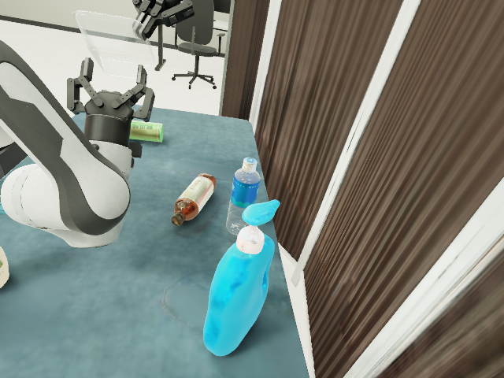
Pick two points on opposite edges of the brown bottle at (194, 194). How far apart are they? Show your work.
Real span: about 6.3 cm
Opposite edges: (186, 188), (205, 202)
Span in the image = sqrt((205 - 186)^2 + (202 - 188)^2) = 24 px
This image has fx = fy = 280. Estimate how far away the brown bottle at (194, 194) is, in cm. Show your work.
Distance from the camera = focal length * real span / span in the image = 280 * 6.3 / 24 = 73.5 cm
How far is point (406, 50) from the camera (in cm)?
80.9
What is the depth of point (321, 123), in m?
1.159
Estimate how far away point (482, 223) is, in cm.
45.3
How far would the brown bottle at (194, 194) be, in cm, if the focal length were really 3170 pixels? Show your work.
Distance from the camera = focal length * real span / span in the image = 3170 * 6.3 / 24 = 832.1 cm
